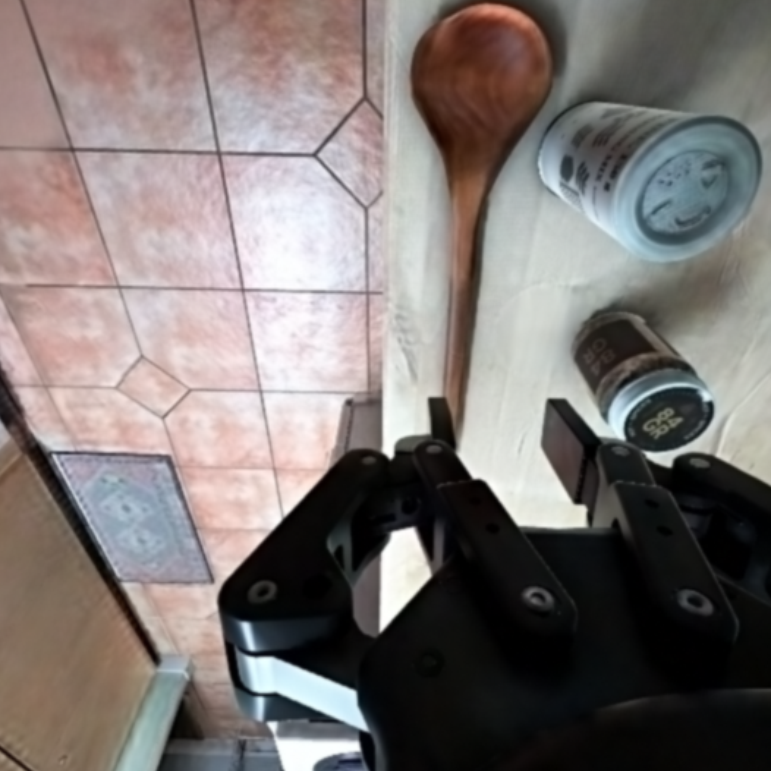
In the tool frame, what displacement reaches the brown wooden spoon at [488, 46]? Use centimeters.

The gripper should go 0.6 centimeters to the right, 15.3 centimeters up and 10.6 centimeters forward.

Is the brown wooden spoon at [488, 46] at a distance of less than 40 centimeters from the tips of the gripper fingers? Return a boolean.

true

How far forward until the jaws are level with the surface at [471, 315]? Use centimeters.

I'd say 14.7 centimeters.

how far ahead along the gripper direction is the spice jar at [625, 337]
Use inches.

4.3 inches or so.

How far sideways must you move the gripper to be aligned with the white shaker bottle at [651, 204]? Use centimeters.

Close to 5.5 centimeters to the right.

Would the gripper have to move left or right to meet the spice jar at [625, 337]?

Right, no doubt.

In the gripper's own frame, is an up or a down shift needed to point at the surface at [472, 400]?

In gripper coordinates, pointing straight at the surface at [472, 400] requires the gripper to move down.

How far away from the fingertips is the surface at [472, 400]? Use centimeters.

approx 17.8 centimeters

